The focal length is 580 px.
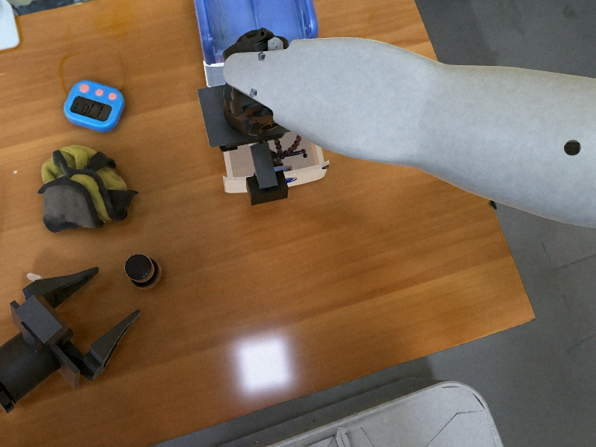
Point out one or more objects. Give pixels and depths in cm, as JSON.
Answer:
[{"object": "blue digital timer", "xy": [88, 101], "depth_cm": 75.9}, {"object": "dark bead necklaces", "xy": [282, 154], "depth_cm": 75.9}]

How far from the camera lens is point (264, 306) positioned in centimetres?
72.9

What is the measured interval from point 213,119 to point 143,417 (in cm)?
35.7

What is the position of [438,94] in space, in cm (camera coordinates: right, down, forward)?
(10.4, -9.5, 43.0)

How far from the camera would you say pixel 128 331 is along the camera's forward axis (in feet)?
2.325

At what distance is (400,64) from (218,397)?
0.453 meters

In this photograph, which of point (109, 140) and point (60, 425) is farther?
point (109, 140)

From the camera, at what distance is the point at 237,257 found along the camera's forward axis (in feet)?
2.430

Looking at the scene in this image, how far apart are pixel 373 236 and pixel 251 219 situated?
0.160 metres

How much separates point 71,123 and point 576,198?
62.0 cm

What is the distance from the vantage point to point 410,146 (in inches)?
17.46

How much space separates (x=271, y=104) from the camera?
18.90 inches

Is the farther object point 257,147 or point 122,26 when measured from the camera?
point 122,26

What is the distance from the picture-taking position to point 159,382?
0.698m

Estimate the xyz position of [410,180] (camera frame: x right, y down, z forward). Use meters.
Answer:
(0.151, -0.058, 0.784)

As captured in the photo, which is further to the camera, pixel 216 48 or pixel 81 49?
pixel 81 49

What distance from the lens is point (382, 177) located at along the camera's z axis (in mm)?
782

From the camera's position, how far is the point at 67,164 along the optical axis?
68.1 centimetres
